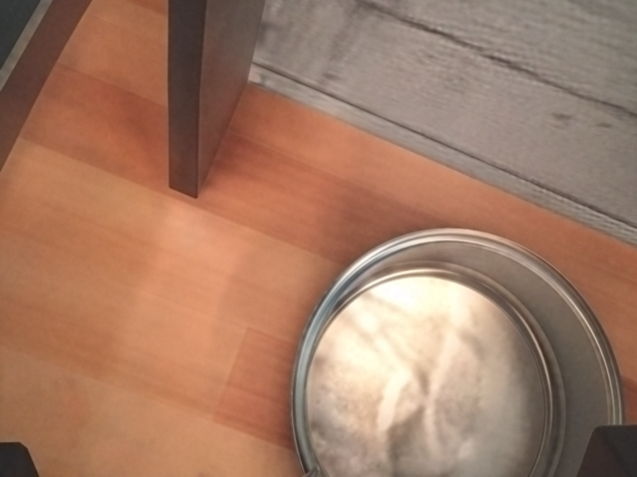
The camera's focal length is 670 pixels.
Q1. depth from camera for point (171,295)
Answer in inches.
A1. About 8.0 inches.

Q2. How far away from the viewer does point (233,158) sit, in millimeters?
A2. About 218 millimeters.

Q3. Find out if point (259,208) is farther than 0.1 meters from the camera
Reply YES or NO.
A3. YES.

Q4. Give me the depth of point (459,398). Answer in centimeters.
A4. About 21.4 centimeters.

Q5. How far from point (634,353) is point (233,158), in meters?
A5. About 0.153 meters.

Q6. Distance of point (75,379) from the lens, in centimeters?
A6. About 19.3 centimeters.

